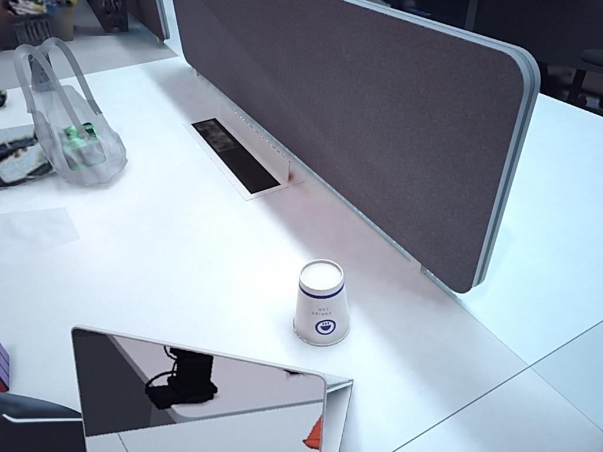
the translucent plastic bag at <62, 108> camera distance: 37.8 inches
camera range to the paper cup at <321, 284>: 21.4 inches
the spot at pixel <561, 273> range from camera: 26.1 inches
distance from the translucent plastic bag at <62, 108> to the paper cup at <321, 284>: 29.2 inches
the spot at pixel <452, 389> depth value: 20.6 inches
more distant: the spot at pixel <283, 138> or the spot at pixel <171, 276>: the spot at pixel <283, 138>
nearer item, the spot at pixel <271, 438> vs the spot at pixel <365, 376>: the spot at pixel <271, 438>
